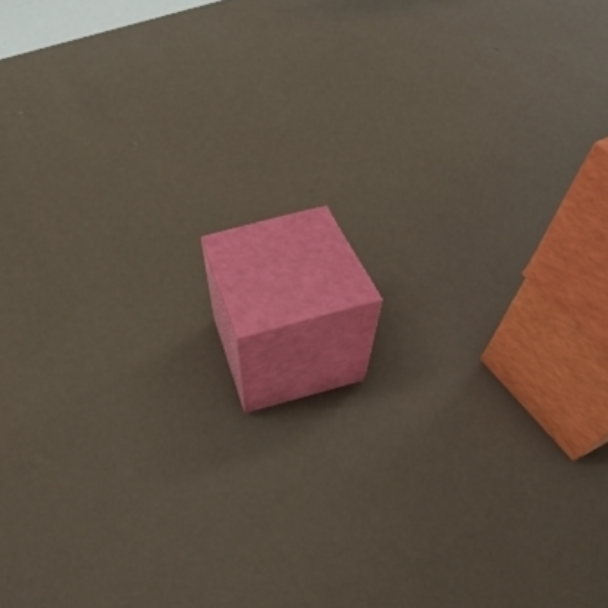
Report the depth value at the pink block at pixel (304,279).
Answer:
Approximately 226 millimeters
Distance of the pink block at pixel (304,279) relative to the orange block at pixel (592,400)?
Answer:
Approximately 124 millimeters
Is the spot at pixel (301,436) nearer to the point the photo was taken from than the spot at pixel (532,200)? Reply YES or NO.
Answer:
YES
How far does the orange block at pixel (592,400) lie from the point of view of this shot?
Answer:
Approximately 225 millimeters
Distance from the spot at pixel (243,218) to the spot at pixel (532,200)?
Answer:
Approximately 180 millimeters
